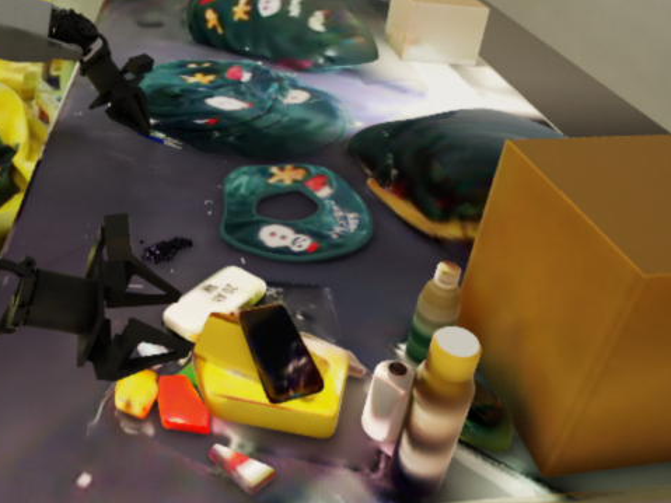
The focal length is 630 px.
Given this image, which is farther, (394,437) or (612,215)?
(394,437)

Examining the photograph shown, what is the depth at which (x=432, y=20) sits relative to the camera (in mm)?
1894

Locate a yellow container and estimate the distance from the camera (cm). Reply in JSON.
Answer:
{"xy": [216, 373], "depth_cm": 76.9}

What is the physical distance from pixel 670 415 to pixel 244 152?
0.903 metres

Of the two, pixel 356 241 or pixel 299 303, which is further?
pixel 356 241

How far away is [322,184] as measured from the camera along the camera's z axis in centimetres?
123.1

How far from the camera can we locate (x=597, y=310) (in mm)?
643

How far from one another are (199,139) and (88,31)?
29.0 cm

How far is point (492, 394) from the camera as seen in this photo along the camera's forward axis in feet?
2.531

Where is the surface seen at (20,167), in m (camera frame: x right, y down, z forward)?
(-0.888, -0.237, 1.786)

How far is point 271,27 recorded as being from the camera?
181.0 cm

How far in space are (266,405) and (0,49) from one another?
2.717 feet

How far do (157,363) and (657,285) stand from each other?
487mm

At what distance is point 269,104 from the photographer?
4.750ft

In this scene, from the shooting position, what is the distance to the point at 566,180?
722 mm

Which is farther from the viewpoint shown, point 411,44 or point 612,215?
point 411,44

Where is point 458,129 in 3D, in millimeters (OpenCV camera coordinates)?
(250, -248, 1281)

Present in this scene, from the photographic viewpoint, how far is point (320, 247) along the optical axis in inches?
41.54
